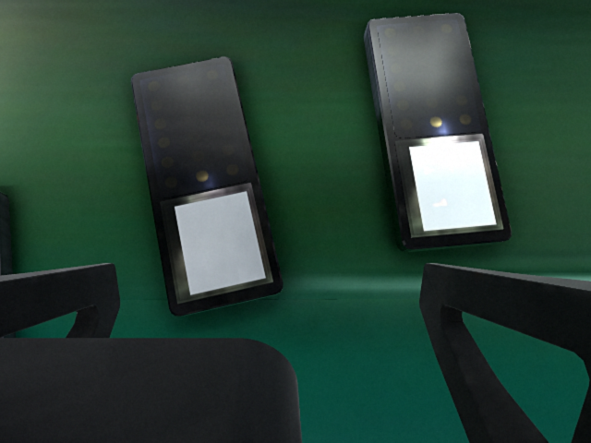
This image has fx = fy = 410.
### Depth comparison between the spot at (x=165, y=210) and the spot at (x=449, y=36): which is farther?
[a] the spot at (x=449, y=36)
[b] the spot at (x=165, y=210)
[a]

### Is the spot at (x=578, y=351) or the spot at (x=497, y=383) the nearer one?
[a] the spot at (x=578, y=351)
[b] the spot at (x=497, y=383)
[a]

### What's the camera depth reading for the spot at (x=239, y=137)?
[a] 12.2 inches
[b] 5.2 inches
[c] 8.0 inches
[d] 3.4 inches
[c]

